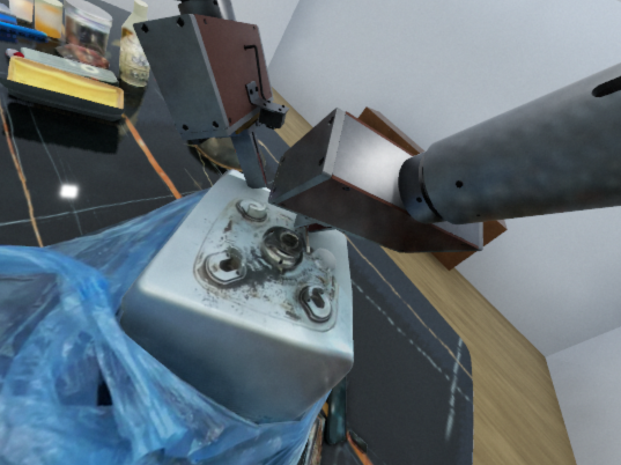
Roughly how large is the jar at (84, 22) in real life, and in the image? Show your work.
Physical span ≈ 11.3 cm
Edge pixels: (77, 44), (92, 3)
Span in pixels = √((92 - 77)² + (44 - 3)²) = 44 px
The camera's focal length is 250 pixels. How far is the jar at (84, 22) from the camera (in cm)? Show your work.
Distance from the camera = focal length × physical span / span in pixels = 250 × 11.3 / 44 = 64.2 cm
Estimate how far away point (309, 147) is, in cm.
16.0
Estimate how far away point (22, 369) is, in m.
0.16
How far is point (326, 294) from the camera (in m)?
0.26
